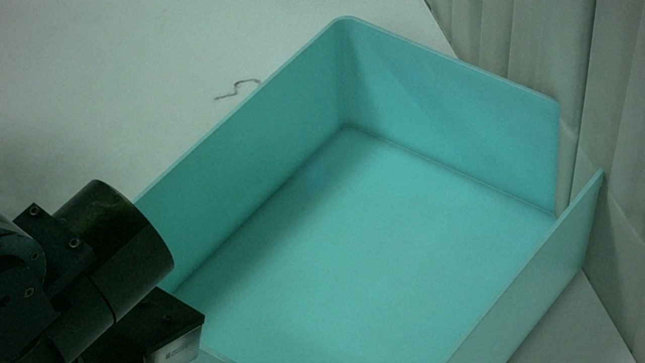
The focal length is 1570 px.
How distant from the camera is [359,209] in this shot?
3.811 ft

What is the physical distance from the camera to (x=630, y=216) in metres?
1.014

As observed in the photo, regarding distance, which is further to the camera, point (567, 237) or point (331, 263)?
point (331, 263)

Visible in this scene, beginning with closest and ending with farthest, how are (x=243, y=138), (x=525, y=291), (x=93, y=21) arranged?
(x=525, y=291), (x=243, y=138), (x=93, y=21)

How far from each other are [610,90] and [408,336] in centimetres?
21.8

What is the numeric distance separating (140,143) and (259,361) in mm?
247

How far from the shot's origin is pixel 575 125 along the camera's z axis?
1.079m

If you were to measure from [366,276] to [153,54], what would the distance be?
31.1 centimetres

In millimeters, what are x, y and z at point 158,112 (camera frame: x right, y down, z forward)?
(-131, -55, 1252)

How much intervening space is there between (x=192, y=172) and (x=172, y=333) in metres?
0.239

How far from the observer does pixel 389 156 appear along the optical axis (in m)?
1.202

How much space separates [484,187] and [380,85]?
110 millimetres

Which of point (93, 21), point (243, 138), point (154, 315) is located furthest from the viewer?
point (93, 21)

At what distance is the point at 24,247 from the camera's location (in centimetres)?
69.4

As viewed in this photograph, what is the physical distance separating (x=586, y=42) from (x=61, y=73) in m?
0.468

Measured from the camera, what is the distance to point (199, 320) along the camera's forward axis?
869 mm

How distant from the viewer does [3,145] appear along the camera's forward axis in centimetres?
122.8

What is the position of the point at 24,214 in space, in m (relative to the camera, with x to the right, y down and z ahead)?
(-0.145, 0.016, 0.762)

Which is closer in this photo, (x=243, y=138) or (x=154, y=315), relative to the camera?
(x=154, y=315)

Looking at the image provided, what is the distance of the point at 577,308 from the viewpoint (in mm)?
1089

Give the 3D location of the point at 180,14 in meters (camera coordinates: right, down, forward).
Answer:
(-0.122, -0.143, 1.344)

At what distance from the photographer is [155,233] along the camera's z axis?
770mm

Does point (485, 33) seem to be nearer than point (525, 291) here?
No
